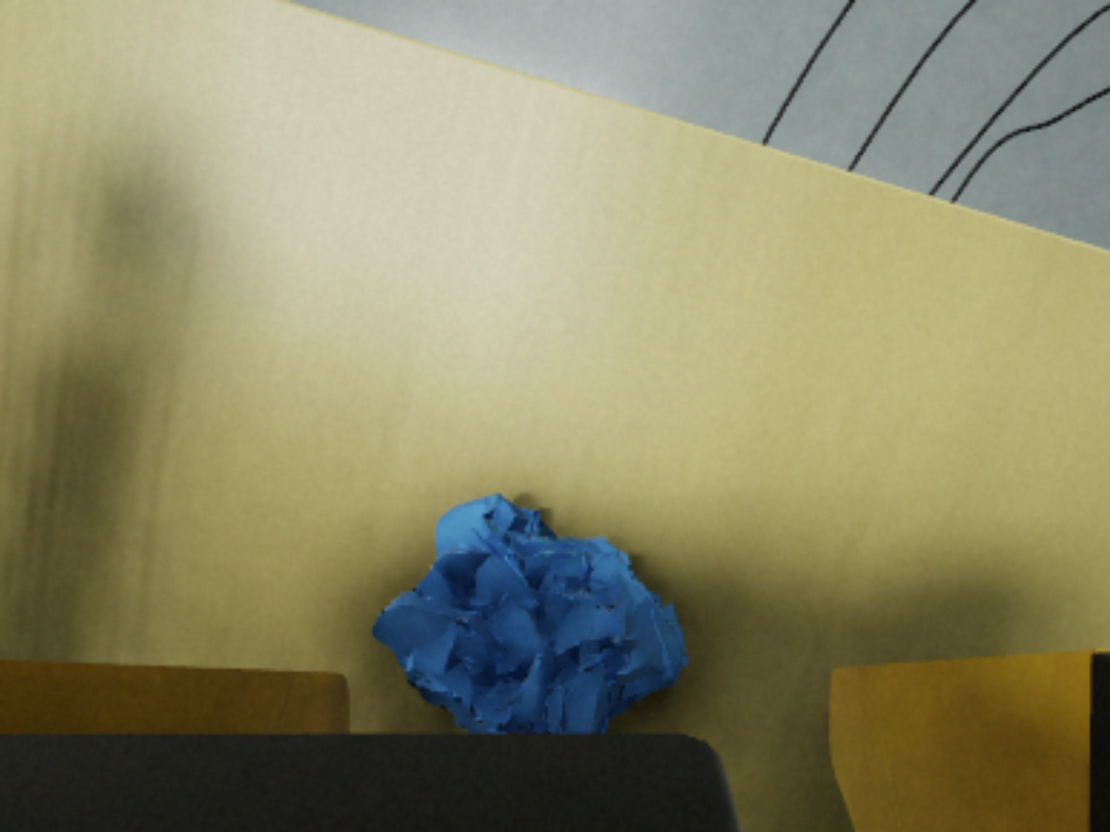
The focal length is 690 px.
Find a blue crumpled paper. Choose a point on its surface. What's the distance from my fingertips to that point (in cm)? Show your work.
Where the fingertips would meet: at (593, 723), depth ≈ 10.4 cm
Blue crumpled paper: at (506, 626), depth ≈ 11.1 cm
Forward = object depth − fingertip depth = 11.1 − 10.4 = 0.7 cm
Right of the fingertips ≈ -1.5 cm
Down from the fingertips ≈ -1.2 cm
Straight-line distance = √(forward² + right² + down²) = √(0.7² + (-1.5)² + (-1.2)²) = 2.0 cm
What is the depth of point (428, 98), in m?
0.115
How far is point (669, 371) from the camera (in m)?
0.125
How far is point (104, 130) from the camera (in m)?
0.114
